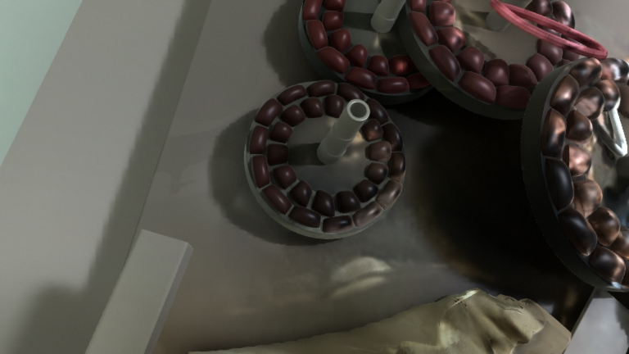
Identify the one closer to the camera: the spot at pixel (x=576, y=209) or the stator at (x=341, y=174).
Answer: The spot at pixel (x=576, y=209), I think.
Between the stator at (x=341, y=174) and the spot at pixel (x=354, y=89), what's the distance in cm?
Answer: About 6.8 cm apart.
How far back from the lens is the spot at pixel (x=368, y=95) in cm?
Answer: Maybe 37.8 cm.
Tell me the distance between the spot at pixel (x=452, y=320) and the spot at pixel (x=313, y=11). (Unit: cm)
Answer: Around 24.8 cm.
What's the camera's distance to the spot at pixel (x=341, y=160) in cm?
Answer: I'd estimate 35.3 cm.
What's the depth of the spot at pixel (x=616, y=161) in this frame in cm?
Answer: 33.0 cm, roughly.
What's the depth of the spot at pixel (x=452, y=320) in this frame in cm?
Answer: Its depth is about 30.5 cm.
